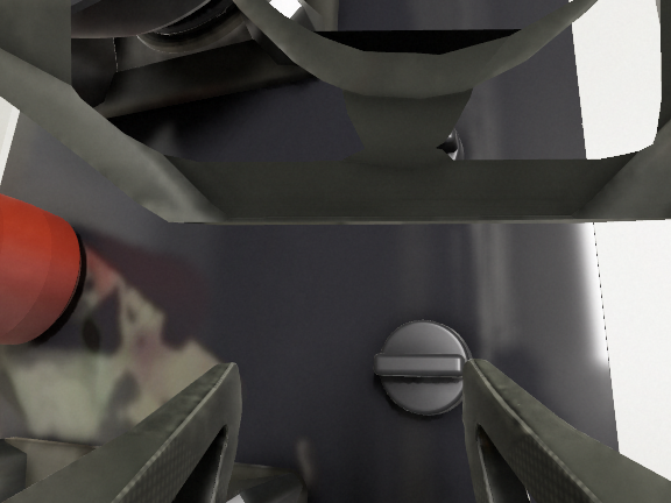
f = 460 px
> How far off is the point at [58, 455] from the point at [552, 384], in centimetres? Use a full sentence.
Measured in 3D, the distance from the point at [552, 384] to the point at [58, 455] is 28.6 cm.
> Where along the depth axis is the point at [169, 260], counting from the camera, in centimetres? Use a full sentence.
From the lens, the point at [169, 260] is about 30.9 cm away.
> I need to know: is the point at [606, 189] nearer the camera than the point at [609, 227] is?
yes
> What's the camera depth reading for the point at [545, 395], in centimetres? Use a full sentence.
The point at [545, 395] is at a depth of 20.8 cm.
